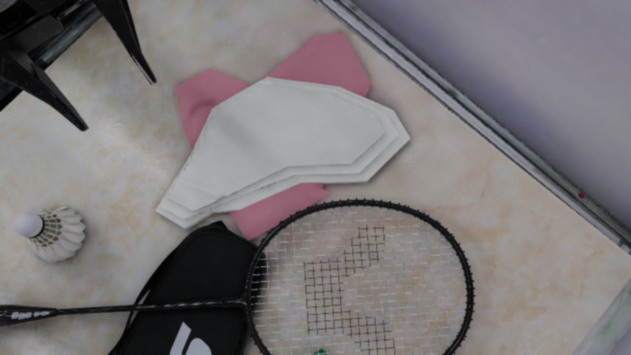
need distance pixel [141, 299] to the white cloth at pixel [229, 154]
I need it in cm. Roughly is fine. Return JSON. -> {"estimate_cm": 20}
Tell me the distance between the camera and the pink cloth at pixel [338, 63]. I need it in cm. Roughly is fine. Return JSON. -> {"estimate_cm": 74}
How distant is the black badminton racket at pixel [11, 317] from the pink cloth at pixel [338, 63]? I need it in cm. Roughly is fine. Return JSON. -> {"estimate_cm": 48}
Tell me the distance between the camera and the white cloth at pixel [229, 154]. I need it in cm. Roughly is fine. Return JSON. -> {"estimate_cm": 70}
